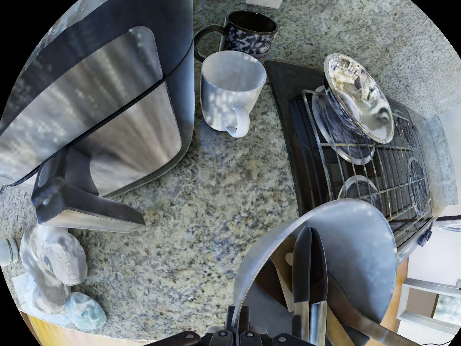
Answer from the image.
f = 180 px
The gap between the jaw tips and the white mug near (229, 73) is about 12.9 inches.
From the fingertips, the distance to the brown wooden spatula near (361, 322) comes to 5.9 inches.
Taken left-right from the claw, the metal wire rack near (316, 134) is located 5.8 inches to the right.
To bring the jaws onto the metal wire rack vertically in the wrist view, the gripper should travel 9.5 inches up.
